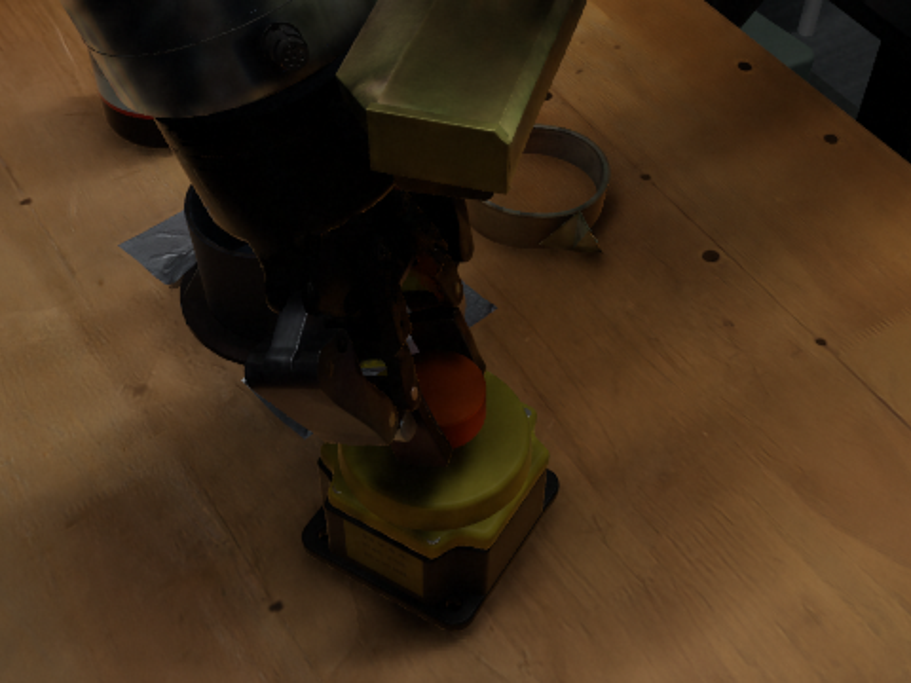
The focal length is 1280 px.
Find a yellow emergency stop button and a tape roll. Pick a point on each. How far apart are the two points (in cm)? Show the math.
Yellow emergency stop button: at (393, 515), depth: about 50.2 cm
Tape roll: at (570, 226), depth: about 67.3 cm
Difference across the image: about 14.9 cm
Depth difference = 67.3 - 50.2 = 17.1 cm
Distance = sqrt(difference across the image^2 + depth difference^2) = sqrt(14.9^2 + 17.1^2) = 22.7 cm
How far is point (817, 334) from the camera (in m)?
0.66
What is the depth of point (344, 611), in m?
0.54
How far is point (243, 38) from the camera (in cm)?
34.8
